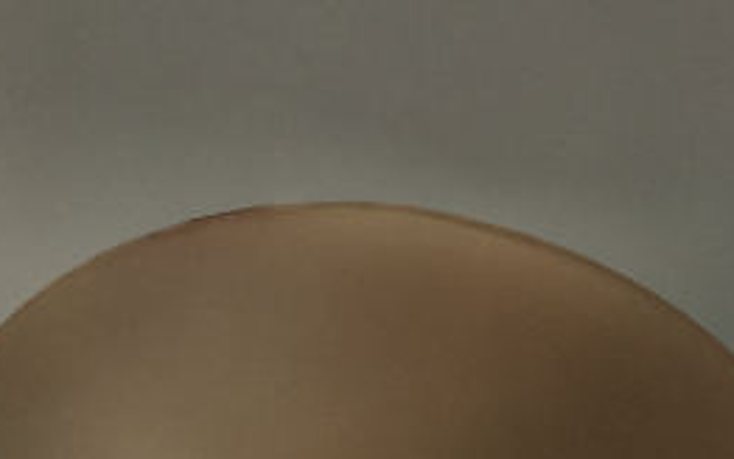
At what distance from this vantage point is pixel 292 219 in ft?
0.353

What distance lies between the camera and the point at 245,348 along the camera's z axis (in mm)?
110

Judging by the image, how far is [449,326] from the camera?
0.358 ft

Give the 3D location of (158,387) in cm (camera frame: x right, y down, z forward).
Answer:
(-1.4, 1.1, 11.1)

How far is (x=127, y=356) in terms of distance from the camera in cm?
11.1

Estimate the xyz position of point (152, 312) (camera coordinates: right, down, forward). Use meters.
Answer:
(-0.014, 0.006, 0.110)

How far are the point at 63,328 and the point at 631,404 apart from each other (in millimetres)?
38

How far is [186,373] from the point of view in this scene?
0.111 metres

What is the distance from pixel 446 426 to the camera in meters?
0.111

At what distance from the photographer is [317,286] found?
0.109 metres

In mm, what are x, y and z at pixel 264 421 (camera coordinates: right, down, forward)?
(-7, 13, 112)

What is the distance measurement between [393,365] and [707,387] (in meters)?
0.021

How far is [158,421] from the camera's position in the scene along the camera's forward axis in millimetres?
112

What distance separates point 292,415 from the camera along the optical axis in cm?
11.2

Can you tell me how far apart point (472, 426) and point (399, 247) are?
0.53 inches
